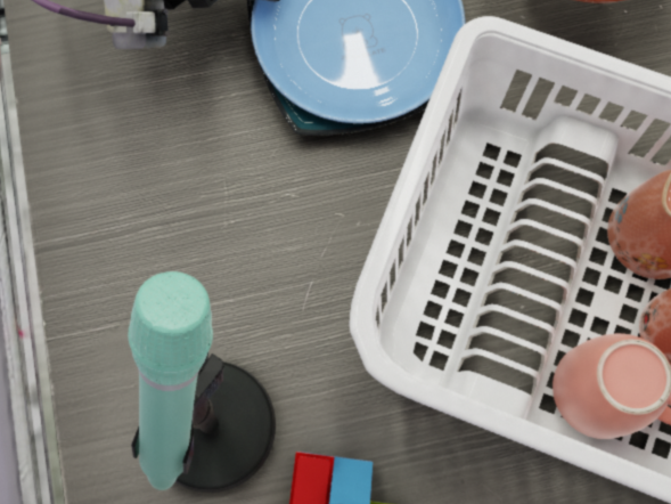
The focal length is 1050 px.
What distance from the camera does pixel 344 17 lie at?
0.997 m

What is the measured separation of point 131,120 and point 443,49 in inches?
11.85

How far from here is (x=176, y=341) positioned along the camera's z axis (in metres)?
0.540

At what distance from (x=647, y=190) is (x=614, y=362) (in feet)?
0.500

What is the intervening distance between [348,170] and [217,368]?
324mm

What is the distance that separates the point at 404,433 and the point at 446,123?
0.880 feet

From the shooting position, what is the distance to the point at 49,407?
930 millimetres

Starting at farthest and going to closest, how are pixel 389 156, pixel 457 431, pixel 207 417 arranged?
1. pixel 389 156
2. pixel 457 431
3. pixel 207 417

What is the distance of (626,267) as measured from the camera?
95.7 centimetres

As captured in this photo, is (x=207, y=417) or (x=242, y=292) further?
(x=242, y=292)

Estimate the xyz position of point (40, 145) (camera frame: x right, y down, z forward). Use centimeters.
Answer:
(-27.7, -10.0, 97.4)

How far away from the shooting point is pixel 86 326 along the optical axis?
932 mm

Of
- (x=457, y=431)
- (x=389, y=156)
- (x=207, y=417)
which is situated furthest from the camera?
(x=389, y=156)

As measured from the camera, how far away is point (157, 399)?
0.600 meters

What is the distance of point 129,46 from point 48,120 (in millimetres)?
159

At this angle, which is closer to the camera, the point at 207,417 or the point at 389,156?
the point at 207,417

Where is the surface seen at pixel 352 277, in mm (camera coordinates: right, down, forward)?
(15, 23, 949)

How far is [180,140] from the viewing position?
97.8cm

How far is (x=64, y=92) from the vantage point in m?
0.988

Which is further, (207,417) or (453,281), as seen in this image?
(453,281)

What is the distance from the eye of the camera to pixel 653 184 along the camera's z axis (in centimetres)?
87.4

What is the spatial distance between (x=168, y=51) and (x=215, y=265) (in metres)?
0.217

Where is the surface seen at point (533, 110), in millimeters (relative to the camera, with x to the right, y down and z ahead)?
(186, -134, 993)
